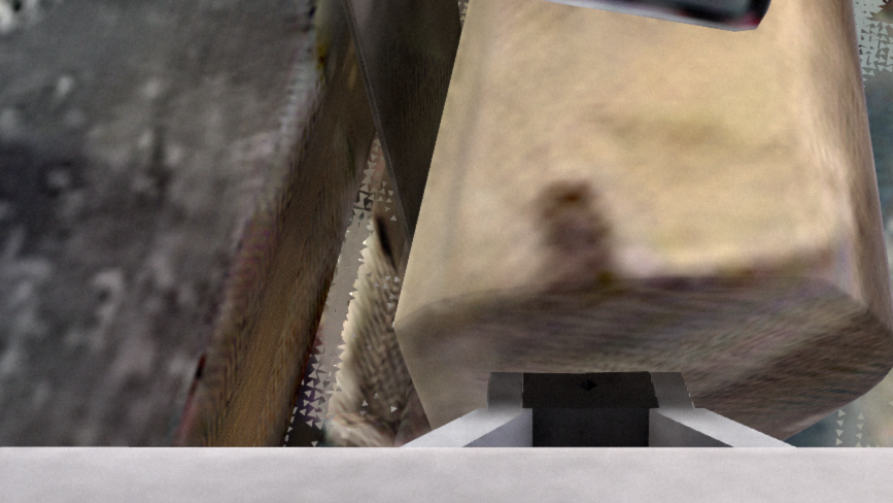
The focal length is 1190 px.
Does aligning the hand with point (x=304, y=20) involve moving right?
No.
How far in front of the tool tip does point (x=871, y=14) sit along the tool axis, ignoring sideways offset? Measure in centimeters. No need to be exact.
That'd be 14 cm.
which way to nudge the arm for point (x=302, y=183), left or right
Left, as far as I can tell.
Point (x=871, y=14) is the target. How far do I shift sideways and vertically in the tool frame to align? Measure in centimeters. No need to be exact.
Shift 8 cm to the right and 5 cm up.
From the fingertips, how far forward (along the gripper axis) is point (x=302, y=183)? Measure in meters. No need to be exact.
0.07 m in the pointing direction.
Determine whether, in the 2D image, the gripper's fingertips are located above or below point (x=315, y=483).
The gripper's fingertips appear above point (x=315, y=483) in the 2D image.
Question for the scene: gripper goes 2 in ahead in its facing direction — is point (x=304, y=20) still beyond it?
Yes.
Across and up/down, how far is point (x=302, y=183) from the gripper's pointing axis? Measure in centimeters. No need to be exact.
To center point (x=302, y=183) on the tool axis, the gripper moves 5 cm to the left and 2 cm up.
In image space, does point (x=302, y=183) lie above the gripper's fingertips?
Yes.
